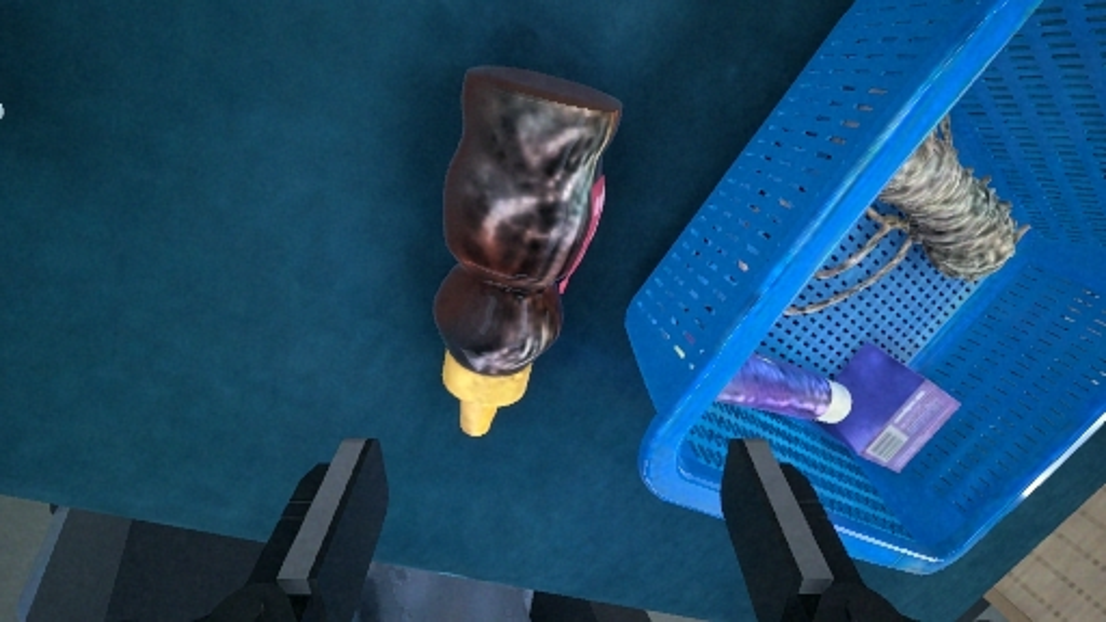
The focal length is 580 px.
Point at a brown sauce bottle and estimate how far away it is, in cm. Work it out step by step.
Pixel: (513, 204)
Opposite edges: (485, 375), (547, 75)
Size in pixels = √((547 − 485)² + (375 − 75)²) = 306 px
Physical size ≈ 11.4 cm
Distance = focal length × physical size ÷ size in pixels = 580 × 11.4 ÷ 306 = 21.6 cm
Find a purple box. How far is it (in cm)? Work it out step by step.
Pixel: (882, 396)
Opposite edges: (836, 375), (926, 441)
Size in pixels = √((926 − 836)² + (441 − 375)²) = 112 px
Physical size ≈ 7.9 cm
Distance = focal length × physical size ÷ size in pixels = 580 × 7.9 ÷ 112 = 40.9 cm
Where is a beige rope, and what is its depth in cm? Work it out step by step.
Pixel: (938, 206)
Opposite edges: (923, 250), (987, 175)
Size in pixels = √((987 − 923)² + (250 − 175)²) = 99 px
Physical size ≈ 5.7 cm
Distance = focal length × physical size ÷ size in pixels = 580 × 5.7 ÷ 99 = 33.4 cm
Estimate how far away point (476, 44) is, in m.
0.225
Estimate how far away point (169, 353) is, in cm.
23.9
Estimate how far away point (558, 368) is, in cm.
32.2
